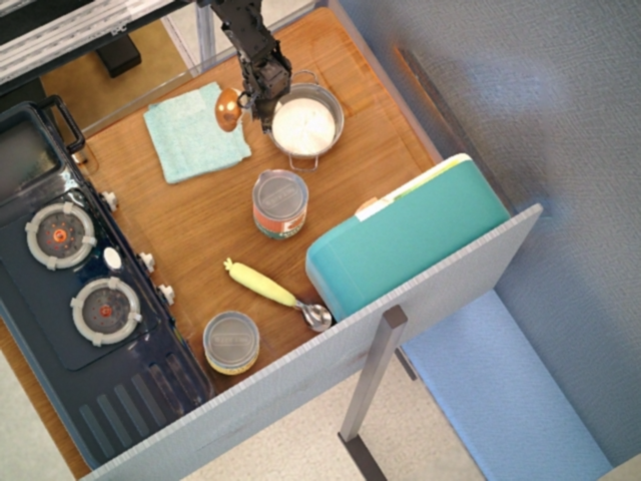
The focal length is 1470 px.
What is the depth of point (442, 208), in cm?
168.9
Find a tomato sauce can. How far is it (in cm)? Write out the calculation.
Location: (286, 187)
Endpoints: (253, 204), (307, 204)
Apparent size = 307 - 253 = 54 px
Physical size ≈ 6.5 cm
Depth = focal length · physical size / apparent size = 1470 · 6.5 / 54 = 176.9 cm
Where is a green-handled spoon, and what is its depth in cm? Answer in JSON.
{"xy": [258, 281], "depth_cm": 180.2}
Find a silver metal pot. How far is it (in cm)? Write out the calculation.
Location: (294, 136)
Endpoints: (289, 157), (325, 88)
Apparent size = √((325 - 289)² + (157 - 88)²) = 78 px
Physical size ≈ 9.9 cm
Depth = focal length · physical size / apparent size = 1470 · 9.9 / 78 = 186.6 cm
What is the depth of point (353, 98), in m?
1.890
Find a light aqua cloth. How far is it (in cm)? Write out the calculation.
Location: (175, 121)
Endpoints: (184, 94), (211, 172)
Apparent size = √((211 - 184)² + (172 - 94)²) = 83 px
Physical size ≈ 11.0 cm
Depth = focal length · physical size / apparent size = 1470 · 11.0 / 83 = 194.8 cm
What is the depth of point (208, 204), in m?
1.844
